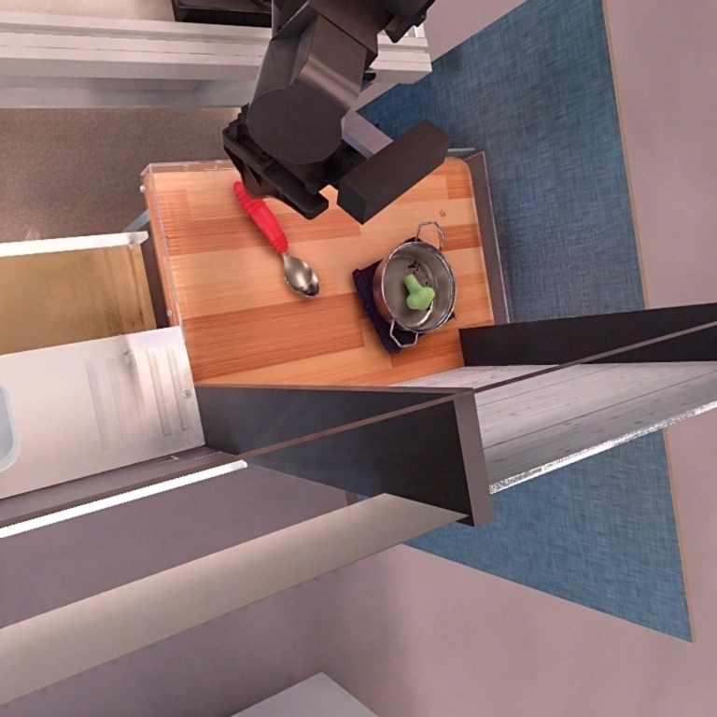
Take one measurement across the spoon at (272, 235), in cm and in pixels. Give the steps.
Physical size ≈ 13.5 cm
Opposite edges: (236, 181), (313, 296)
Apparent size = √((313 - 236)² + (296 - 181)²) = 138 px
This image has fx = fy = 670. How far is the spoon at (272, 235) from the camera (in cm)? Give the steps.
Depth = focal length × physical size / apparent size = 670 × 13.5 / 138 = 65.5 cm
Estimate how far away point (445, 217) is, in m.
0.79
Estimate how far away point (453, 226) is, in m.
0.79
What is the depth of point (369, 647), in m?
1.32
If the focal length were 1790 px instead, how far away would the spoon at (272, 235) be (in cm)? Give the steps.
Depth = focal length × physical size / apparent size = 1790 × 13.5 / 138 = 175.1 cm
